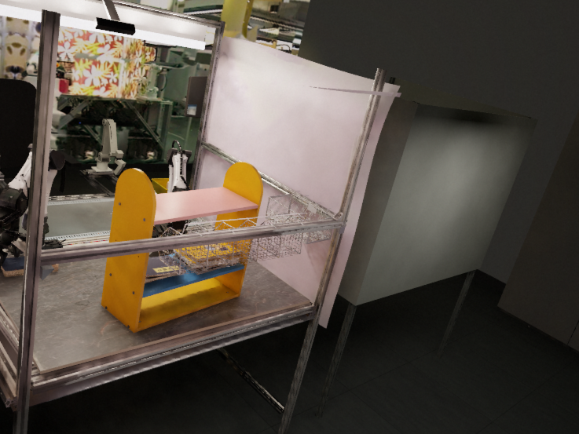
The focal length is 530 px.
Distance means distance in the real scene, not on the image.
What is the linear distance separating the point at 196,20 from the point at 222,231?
4.096 ft

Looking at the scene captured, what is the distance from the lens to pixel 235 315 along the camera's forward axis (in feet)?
6.688

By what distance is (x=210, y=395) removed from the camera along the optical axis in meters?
2.719

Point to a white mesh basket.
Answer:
(313, 207)

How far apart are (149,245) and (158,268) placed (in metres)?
0.347

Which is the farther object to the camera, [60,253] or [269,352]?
[269,352]

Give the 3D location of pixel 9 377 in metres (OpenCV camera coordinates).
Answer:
(-0.806, 0.461, 1.536)

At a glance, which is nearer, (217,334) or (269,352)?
(217,334)

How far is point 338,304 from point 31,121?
8.078 ft

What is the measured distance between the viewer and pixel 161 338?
1.799m

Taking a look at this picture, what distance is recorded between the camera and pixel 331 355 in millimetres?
3306

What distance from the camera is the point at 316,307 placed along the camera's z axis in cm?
232.1

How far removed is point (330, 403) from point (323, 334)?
26.48 inches

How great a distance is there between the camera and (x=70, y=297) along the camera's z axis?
1.901 m

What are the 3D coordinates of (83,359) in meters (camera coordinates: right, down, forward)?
(-0.623, 0.431, 1.618)

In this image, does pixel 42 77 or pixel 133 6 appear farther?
pixel 133 6

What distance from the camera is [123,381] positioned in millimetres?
2671

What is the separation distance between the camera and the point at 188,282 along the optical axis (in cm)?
191.1

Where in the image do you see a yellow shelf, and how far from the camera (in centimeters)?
(137,192), 168.6 centimeters
